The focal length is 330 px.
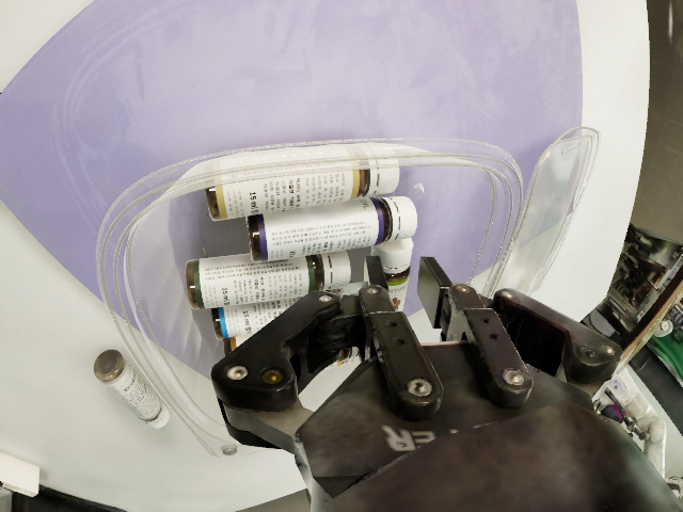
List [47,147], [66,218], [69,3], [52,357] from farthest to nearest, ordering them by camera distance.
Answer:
[52,357] → [66,218] → [47,147] → [69,3]

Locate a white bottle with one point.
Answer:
[136, 395]

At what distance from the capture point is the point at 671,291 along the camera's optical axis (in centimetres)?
75.7

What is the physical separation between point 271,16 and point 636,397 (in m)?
1.694

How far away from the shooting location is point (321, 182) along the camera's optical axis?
12.2 cm

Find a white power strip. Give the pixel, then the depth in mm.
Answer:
(37, 468), 229 mm

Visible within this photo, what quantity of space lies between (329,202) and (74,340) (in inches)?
7.22

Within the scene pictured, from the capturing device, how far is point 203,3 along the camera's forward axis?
0.285 ft

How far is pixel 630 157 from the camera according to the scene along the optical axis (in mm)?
236

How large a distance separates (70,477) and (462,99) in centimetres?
60.1

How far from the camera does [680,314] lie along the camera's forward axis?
90.7 cm

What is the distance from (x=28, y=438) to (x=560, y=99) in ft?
1.869

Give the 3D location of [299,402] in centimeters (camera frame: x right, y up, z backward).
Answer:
(-1.1, -4.0, -8.2)

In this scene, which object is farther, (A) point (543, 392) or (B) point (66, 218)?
(B) point (66, 218)

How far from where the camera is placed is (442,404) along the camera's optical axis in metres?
0.073

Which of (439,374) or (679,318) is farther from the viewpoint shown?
(679,318)

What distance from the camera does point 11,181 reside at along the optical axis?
90 mm

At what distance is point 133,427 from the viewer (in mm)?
230

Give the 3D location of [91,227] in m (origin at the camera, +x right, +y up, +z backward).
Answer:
(-0.116, 0.013, -0.121)
